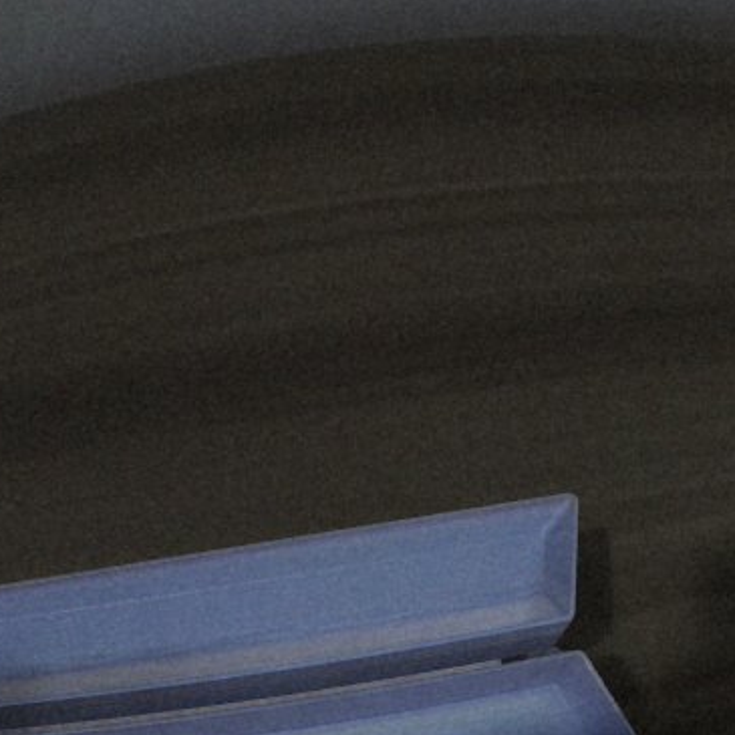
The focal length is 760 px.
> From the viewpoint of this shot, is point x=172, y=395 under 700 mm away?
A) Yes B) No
A)
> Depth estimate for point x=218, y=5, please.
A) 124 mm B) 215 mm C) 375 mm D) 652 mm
D)
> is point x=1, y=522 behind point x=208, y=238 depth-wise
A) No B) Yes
A)
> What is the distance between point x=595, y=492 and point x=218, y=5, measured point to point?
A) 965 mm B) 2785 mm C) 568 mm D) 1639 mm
C)
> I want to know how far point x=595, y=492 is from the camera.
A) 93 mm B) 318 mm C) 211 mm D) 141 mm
B)
